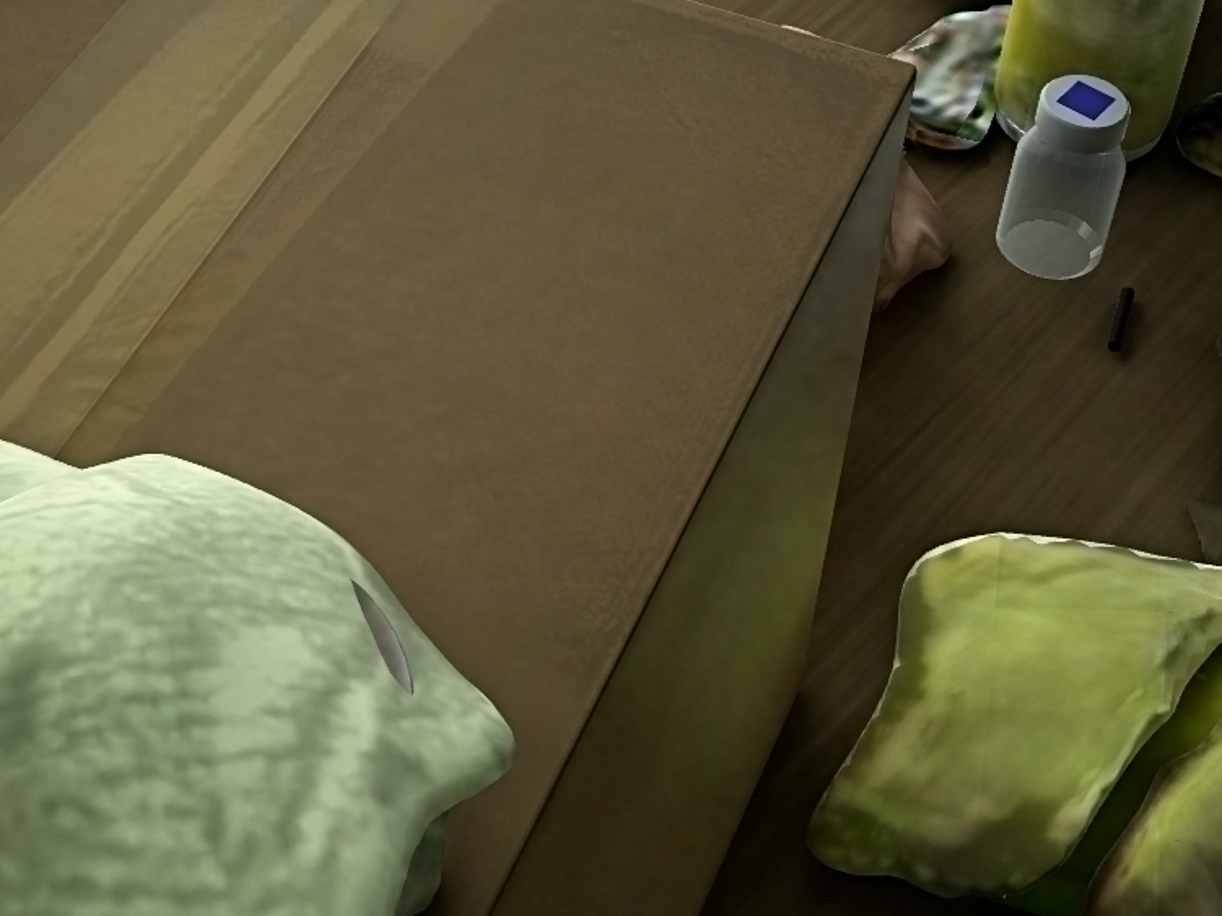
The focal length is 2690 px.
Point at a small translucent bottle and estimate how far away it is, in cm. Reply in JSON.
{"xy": [1063, 215], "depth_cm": 96.9}
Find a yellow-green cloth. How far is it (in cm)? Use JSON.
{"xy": [977, 741], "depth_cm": 82.0}
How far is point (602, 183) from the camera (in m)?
0.647
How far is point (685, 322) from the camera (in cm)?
61.6
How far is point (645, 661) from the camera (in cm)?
58.0
